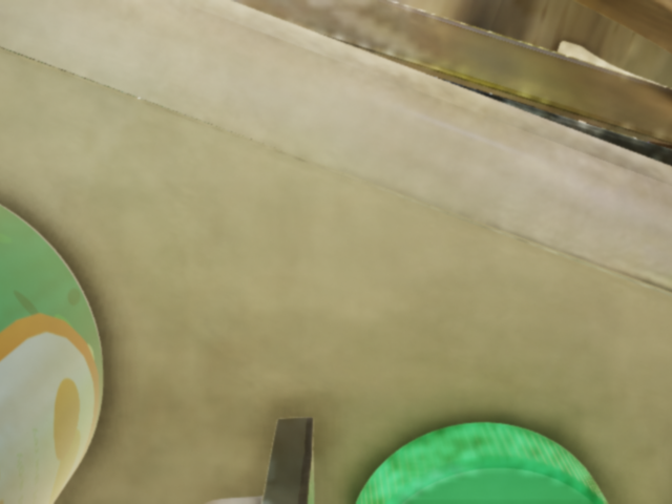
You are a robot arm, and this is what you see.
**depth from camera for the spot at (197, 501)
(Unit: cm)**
Estimated at 18.0cm.

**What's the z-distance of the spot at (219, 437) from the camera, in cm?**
Close to 17.6cm.

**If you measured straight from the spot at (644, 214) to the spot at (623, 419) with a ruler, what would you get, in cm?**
~4.5cm

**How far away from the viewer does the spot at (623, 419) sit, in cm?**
Estimated at 17.6cm.

